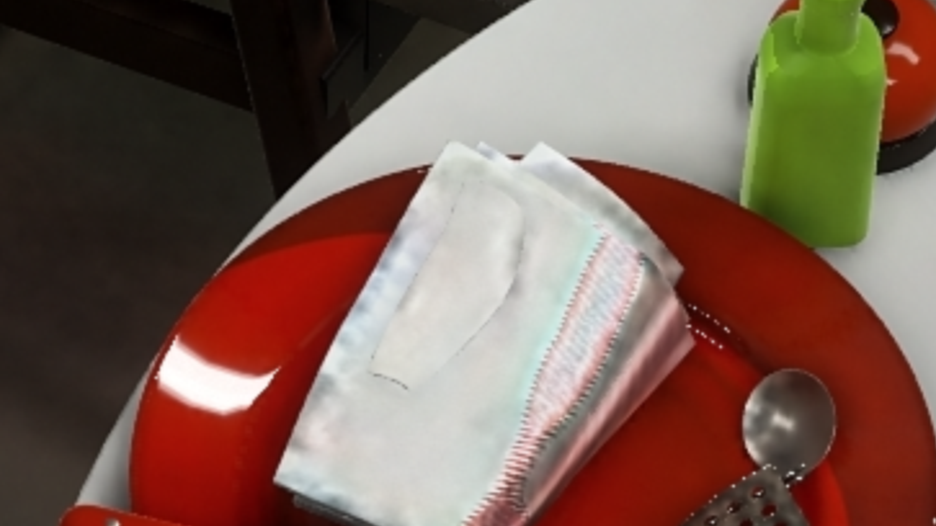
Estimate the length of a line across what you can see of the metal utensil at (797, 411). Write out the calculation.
Physical span ≈ 3.4 cm
Edges: (755, 462), (822, 384)
Span in pixels = √((822 - 755)² + (462 - 384)²) = 103 px
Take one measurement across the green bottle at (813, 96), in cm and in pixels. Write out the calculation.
Physical span ≈ 4.3 cm
Edges: (753, 89), (883, 105)
Span in pixels = √((883 - 753)² + (105 - 89)²) = 131 px
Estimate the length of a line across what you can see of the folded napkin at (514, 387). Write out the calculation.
Physical span ≈ 9.2 cm
Edges: (364, 287), (602, 445)
Span in pixels = √((602 - 364)² + (445 - 287)²) = 286 px
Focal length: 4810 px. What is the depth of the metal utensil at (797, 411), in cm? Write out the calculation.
Depth = focal length × physical span / span in pixels = 4810 × 3.4 / 103 = 158.8 cm
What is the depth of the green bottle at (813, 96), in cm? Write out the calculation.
Depth = focal length × physical span / span in pixels = 4810 × 4.3 / 131 = 157.9 cm
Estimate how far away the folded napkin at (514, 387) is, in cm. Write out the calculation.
Depth = focal length × physical span / span in pixels = 4810 × 9.2 / 286 = 154.7 cm
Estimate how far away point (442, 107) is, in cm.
165.3
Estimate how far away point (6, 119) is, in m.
2.61
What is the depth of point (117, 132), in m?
2.60
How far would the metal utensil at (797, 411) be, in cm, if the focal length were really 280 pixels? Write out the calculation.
Depth = focal length × physical span / span in pixels = 280 × 3.4 / 103 = 9.2 cm
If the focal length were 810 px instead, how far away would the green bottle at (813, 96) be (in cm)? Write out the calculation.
Depth = focal length × physical span / span in pixels = 810 × 4.3 / 131 = 26.6 cm
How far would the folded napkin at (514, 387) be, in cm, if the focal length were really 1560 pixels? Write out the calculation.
Depth = focal length × physical span / span in pixels = 1560 × 9.2 / 286 = 50.2 cm
